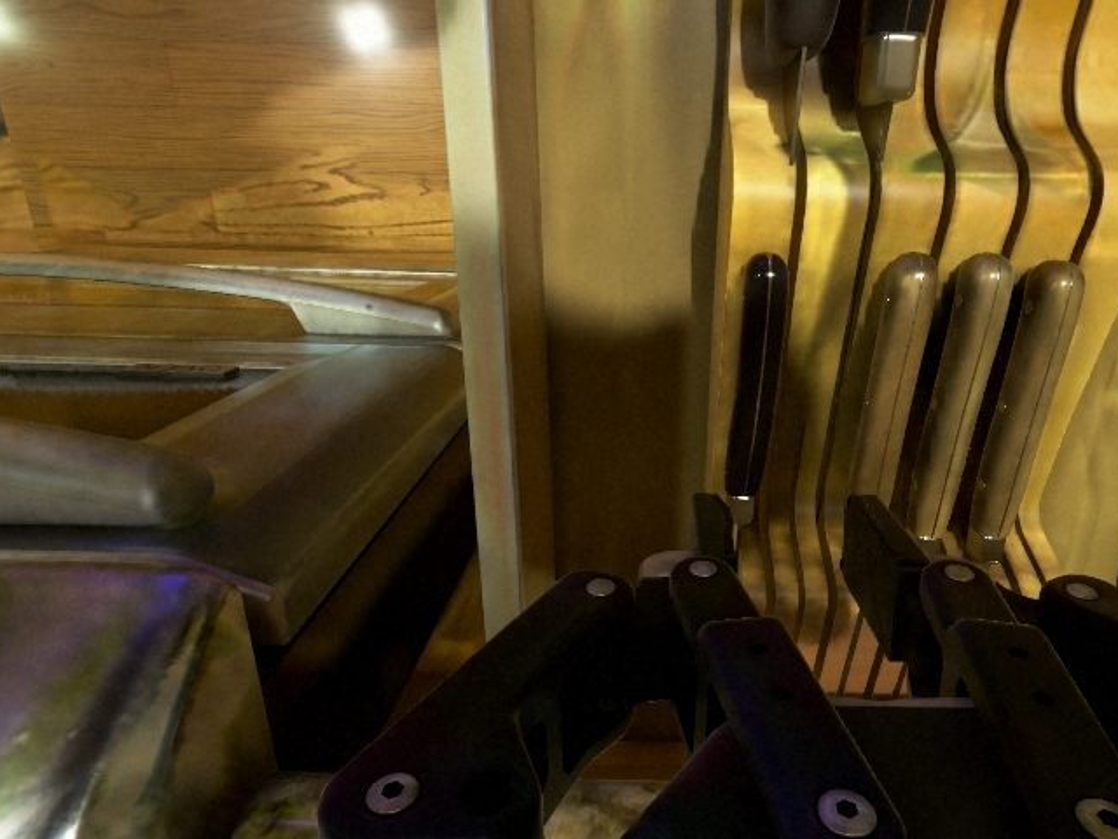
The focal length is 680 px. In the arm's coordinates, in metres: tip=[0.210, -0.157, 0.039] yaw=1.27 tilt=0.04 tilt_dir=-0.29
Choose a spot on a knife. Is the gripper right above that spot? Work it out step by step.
Knife: at (790, 41)
Going straight down, the gripper lands at: (747, 434)
Error right in the picture ≈ 0.005 m
Error up in the picture ≈ 0.119 m
Picture right, in the arm's axes = (cos(yaw), sin(yaw)) = (cos(1.27), sin(1.27)) = (0.296, 0.955)
Picture up, in the arm's axes = (-sin(yaw), cos(yaw)) = (-0.955, 0.296)
Move = error right × picture right + error up × picture up = 0.005 × (0.296, 0.955) + 0.119 × (-0.955, 0.296) = (-0.112, 0.040) m
New position = tip + move = (0.210, -0.157) + (-0.112, 0.040) = (0.098, -0.117) m
Length of the move = √((-0.112)² + 0.040²) = 0.119 m
Lined up (within 0.02 m)? 0.119 ≥ 0.02, so no
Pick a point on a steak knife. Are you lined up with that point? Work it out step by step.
Steak knife: at (1003, 495)
Going straight down, the gripper lands at: (747, 434)
Error right in the picture ≈ 0.090 m
Error up in the picture ≈ -0.021 m
Picture right, in the arm's axes = (cos(yaw), sin(yaw)) = (cos(1.27), sin(1.27)) = (0.296, 0.955)
Picture up, in the arm's axes = (-sin(yaw), cos(yaw)) = (-0.955, 0.296)
Move = error right × picture right + error up × picture up = 0.090 × (0.296, 0.955) + (-0.021) × (-0.955, 0.296) = (0.047, 0.080) m
New position = tip + move = (0.210, -0.157) + (0.047, 0.080) = (0.257, -0.077) m
Length of the move = √(0.047² + 0.080²) = 0.093 m
Lined up (within 0.02 m)? 0.093 ≥ 0.02, so no
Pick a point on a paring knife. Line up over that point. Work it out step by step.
Paring knife: at (772, 312)
Going straight down, the gripper lands at: (747, 434)
Error right in the picture ≈ 0.005 m
Error up in the picture ≈ 0.042 m
Picture right, in the arm's axes = (cos(yaw), sin(yaw)) = (cos(1.27), sin(1.27)) = (0.296, 0.955)
Picture up, in the arm's axes = (-sin(yaw), cos(yaw)) = (-0.955, 0.296)
Move = error right × picture right + error up × picture up = 0.005 × (0.296, 0.955) + 0.042 × (-0.955, 0.296) = (-0.039, 0.017) m
New position = tip + move = (0.210, -0.157) + (-0.039, 0.017) = (0.171, -0.140) m
Length of the move = √((-0.039)² + 0.017²) = 0.043 m
Lined up to begin with (within 0.02 m)? 0.043 ≥ 0.02, so no
